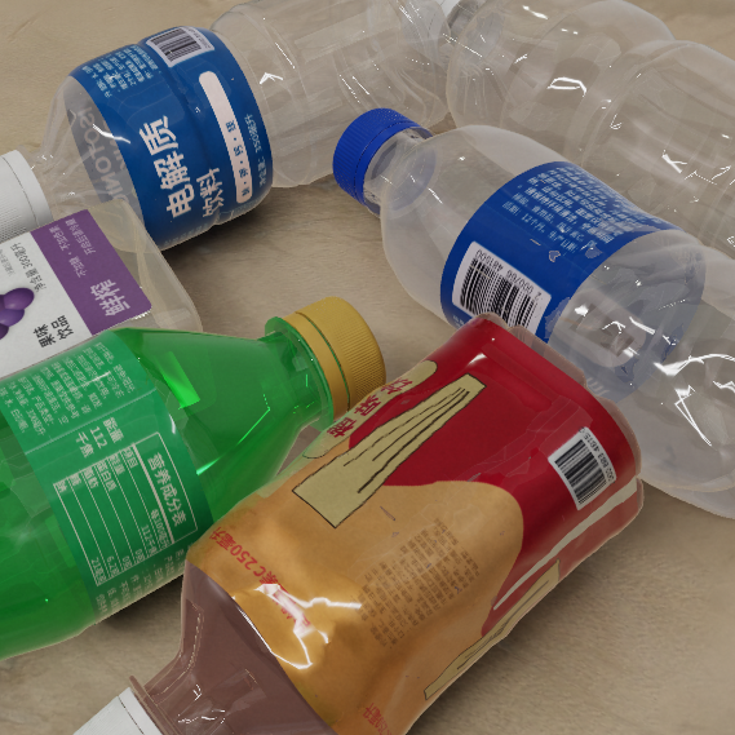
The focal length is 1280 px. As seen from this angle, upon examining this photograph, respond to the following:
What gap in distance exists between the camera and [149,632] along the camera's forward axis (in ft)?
1.046

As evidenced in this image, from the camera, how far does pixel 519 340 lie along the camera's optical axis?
0.284m

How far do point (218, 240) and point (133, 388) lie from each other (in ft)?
0.445

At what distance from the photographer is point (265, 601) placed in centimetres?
26.2

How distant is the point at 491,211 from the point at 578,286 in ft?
0.121

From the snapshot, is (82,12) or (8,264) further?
(82,12)

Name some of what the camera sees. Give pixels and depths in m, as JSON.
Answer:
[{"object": "green plastic bottle", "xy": [137, 478], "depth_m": 0.286}, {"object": "clear plastic bottle", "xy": [716, 439], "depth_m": 0.296}]

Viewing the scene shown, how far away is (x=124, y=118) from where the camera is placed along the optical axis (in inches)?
14.58

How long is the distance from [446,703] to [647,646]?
5.0 cm

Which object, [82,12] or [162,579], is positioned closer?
[162,579]

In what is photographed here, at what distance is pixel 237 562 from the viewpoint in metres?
0.269

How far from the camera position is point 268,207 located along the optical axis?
0.429 metres

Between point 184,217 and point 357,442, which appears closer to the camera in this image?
point 357,442

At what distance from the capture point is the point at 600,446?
0.884 feet

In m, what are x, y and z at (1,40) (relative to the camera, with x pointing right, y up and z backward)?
(-0.150, 0.135, -0.515)

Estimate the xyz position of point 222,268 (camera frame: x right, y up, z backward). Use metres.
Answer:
(-0.047, 0.032, -0.410)

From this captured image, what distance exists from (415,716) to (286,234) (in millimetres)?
186

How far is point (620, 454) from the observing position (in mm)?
273
